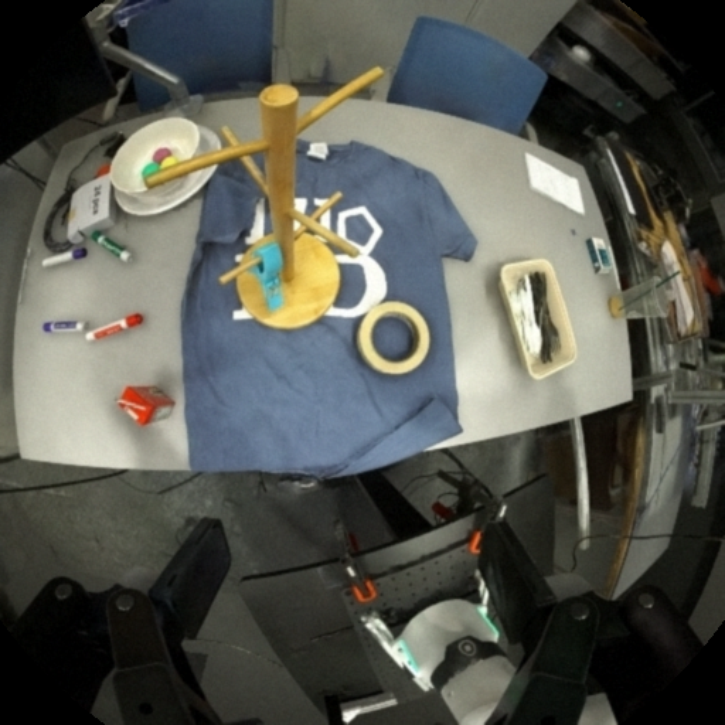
- Does the wooden holder located at (303, 293) or the small teal box located at (602, 265) sit farther from the camera?
- the small teal box
- Can you tell how far the plastic cup located at (643, 302) is from the camera?
- 51 centimetres
- For this image, determine the depth of the white cardboard box located at (91, 194).
- 36 centimetres
- Can you tell how far the spot at (523, 548) is from the camera?
- 7 centimetres
- Is the small red carton located at (147, 397) farther from the camera than the beige tray located at (554, 307)?
- nope
- Compute the depth of the spot at (456, 629) in camera coordinates.
- 33 centimetres
- What distance is the spot at (431, 288) from the camera at?
- 51 centimetres
- How do the spot at (200, 439) and the spot at (661, 401) compare, which is closer to the camera?
- the spot at (200, 439)
